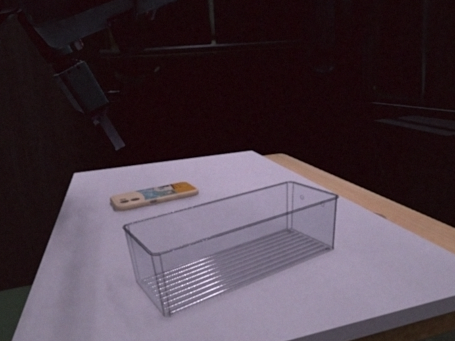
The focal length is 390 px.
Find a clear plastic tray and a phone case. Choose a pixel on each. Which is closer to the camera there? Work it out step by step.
Clear plastic tray: at (291, 233), depth ≈ 46.2 cm
Phone case: at (161, 197), depth ≈ 74.3 cm
Depths: 46.2 < 74.3
Answer: clear plastic tray
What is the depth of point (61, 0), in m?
0.331
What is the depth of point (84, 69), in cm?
61.5
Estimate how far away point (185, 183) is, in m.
0.824
